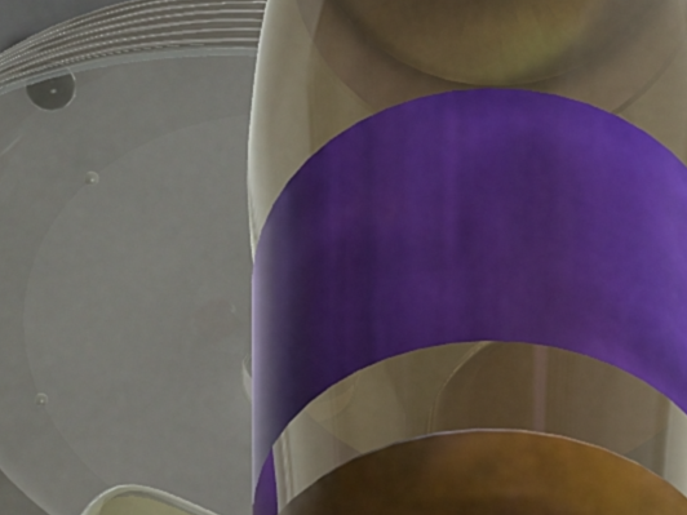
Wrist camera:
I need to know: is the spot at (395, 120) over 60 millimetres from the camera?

Yes.

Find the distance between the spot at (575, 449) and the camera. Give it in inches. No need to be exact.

Approximately 4 inches.

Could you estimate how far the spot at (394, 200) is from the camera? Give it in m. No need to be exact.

Approximately 0.12 metres.

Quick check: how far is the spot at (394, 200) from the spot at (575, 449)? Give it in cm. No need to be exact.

Approximately 3 centimetres.

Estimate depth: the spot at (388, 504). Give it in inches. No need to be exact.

Approximately 4 inches.

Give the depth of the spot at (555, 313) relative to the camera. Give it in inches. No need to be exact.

Approximately 4 inches.

